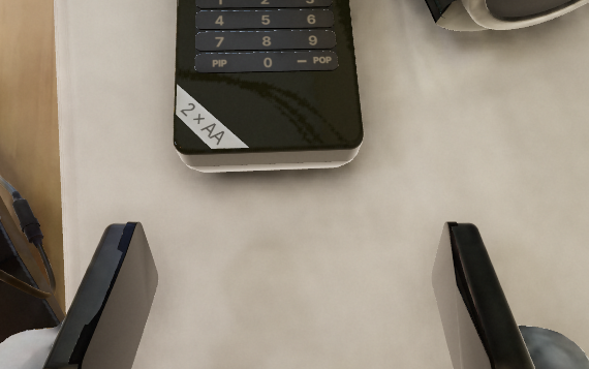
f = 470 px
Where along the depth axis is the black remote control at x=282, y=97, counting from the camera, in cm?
Roughly 13.6 centimetres from the viewpoint.
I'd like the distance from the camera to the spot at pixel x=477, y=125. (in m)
It's about 0.165 metres away.
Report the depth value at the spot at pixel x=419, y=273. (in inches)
5.8 inches.
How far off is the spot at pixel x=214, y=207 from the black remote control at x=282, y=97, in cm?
I'd say 4.3 centimetres.
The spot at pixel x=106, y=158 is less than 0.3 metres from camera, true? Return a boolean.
true
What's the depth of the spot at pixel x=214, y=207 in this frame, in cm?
15.2 centimetres or so.
